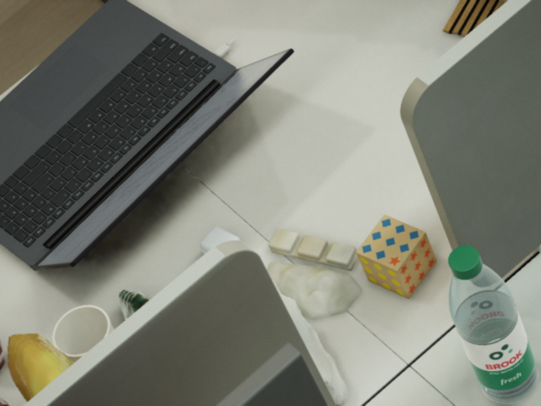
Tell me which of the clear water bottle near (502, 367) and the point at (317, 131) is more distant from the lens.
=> point at (317, 131)
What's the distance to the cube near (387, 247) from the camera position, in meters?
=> 2.19
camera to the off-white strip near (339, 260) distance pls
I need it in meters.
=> 2.25
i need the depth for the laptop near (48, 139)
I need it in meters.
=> 2.49
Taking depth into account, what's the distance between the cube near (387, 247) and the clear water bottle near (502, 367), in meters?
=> 0.22
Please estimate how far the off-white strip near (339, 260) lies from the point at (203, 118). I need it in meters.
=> 0.24
